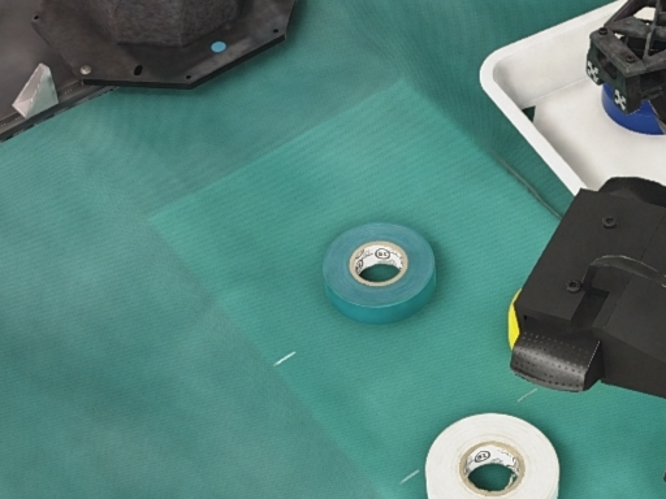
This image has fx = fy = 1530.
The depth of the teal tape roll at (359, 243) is 39in.
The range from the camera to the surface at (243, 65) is 46in.
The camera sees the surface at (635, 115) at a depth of 42in.
